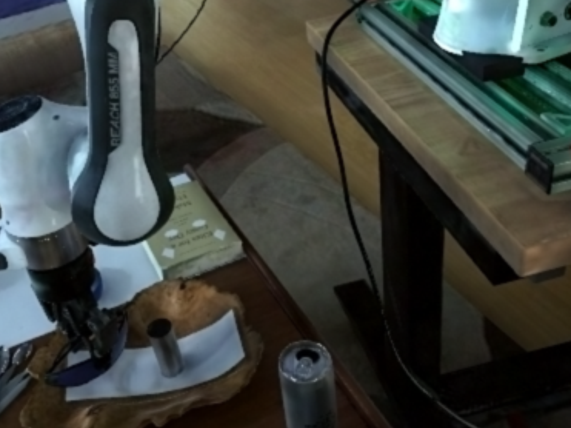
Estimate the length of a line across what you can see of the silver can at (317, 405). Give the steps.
Physical size ≈ 5.5 cm
Endpoints: (284, 409), (336, 404)
Size in pixels = √((336 - 284)² + (409 - 404)²) = 52 px
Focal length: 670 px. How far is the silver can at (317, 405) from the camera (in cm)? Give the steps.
Distance from the camera = focal length × physical size / size in pixels = 670 × 5.5 / 52 = 70.9 cm
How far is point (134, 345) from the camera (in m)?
0.94
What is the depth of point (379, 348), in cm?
122.9
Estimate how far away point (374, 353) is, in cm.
122.2
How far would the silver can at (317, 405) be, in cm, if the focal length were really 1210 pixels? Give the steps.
Distance from the camera = focal length × physical size / size in pixels = 1210 × 5.5 / 52 = 128.0 cm
